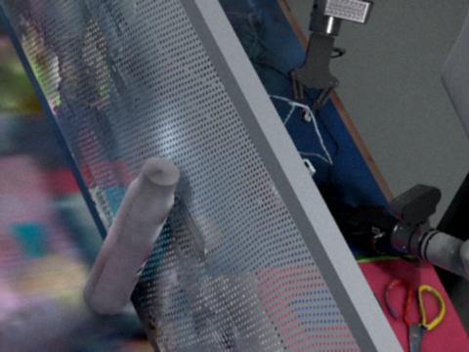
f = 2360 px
- width across the pale grey flask at <141, 212> (m): 0.08
